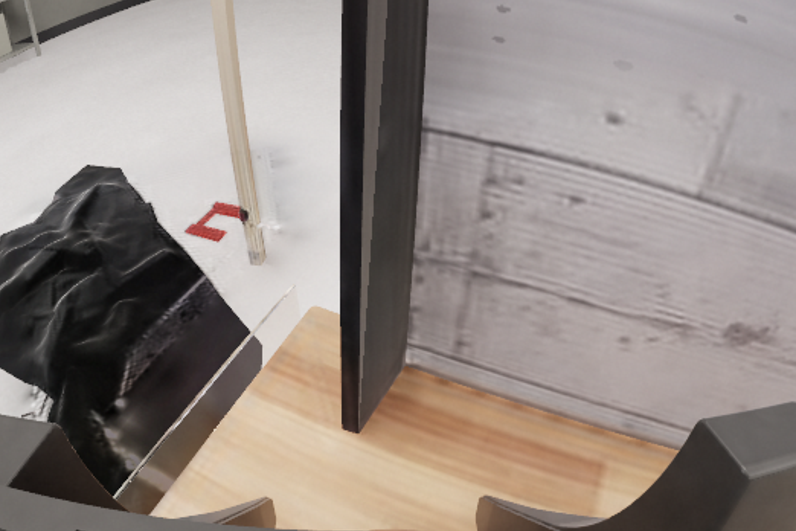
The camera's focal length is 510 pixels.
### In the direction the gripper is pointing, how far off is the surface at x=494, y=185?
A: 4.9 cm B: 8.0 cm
A

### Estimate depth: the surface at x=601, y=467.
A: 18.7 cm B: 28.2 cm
A

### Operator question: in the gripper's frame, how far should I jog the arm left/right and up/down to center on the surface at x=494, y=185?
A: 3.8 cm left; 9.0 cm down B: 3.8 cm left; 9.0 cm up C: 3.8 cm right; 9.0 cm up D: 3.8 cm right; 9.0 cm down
C

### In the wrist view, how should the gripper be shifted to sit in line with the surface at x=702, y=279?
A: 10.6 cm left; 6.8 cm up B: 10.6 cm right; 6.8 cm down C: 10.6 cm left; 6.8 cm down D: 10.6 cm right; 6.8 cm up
D

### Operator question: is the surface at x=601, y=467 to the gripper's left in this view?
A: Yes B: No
B

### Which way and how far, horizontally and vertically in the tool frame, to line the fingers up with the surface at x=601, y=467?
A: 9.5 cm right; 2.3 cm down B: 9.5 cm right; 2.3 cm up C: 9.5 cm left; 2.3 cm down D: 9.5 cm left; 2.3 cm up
A

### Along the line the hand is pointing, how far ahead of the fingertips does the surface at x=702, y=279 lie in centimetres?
2.2 cm

